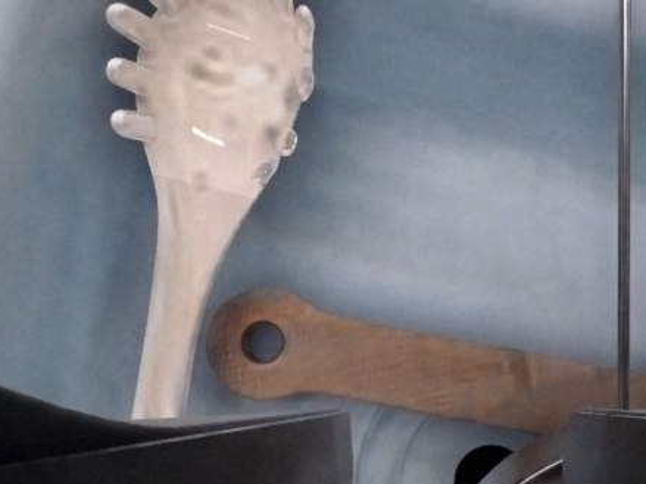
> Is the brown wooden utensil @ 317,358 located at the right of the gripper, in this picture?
No.
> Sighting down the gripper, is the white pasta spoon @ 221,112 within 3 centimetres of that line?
No.
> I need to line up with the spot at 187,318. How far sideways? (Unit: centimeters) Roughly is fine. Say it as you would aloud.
Five centimetres to the left.
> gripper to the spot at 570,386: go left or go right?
Right.
